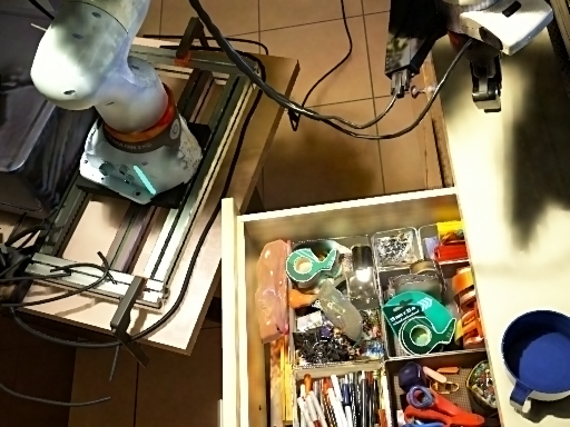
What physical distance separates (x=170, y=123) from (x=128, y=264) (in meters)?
0.254

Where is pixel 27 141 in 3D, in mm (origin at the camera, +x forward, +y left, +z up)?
(1283, 423, 118)

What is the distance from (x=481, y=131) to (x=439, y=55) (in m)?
0.170

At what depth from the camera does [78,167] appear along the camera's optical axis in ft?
4.746

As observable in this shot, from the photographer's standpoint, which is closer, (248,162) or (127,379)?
(248,162)

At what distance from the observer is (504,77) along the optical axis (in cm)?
124.1

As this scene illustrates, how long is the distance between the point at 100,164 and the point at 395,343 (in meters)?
0.595

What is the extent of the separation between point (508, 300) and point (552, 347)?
0.085m

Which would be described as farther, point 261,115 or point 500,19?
point 261,115

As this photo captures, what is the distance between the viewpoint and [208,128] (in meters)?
1.424

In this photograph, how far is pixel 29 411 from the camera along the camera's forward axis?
211.6cm

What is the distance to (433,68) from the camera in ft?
4.231

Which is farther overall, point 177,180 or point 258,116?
point 258,116

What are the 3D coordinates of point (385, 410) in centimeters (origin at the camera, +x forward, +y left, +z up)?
(116.6, -15.0, -29.5)

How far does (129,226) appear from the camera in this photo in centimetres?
136.9

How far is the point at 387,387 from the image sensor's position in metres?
1.183

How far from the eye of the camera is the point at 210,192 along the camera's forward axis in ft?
4.654
